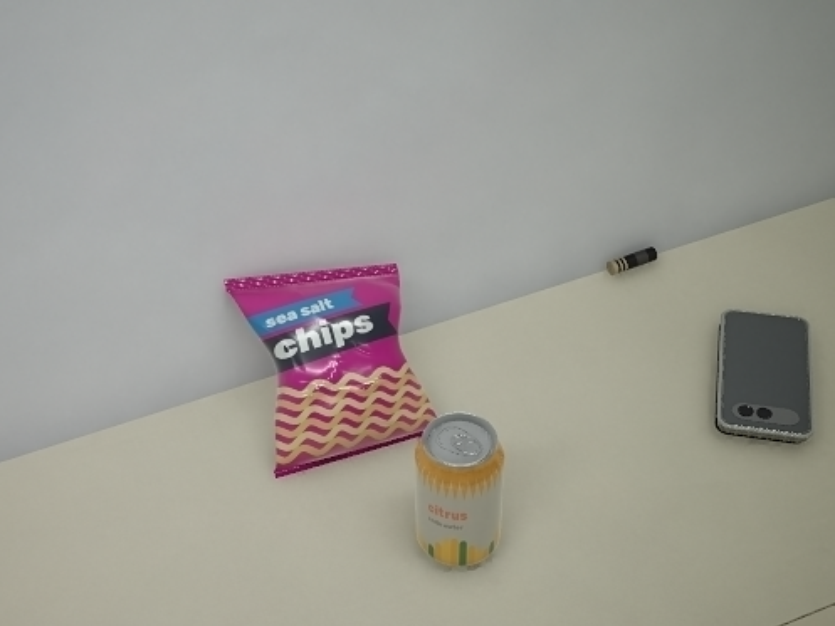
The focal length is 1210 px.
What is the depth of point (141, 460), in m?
1.034
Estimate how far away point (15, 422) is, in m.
1.029
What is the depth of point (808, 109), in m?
1.146
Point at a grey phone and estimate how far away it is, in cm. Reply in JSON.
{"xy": [758, 363], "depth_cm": 103.6}
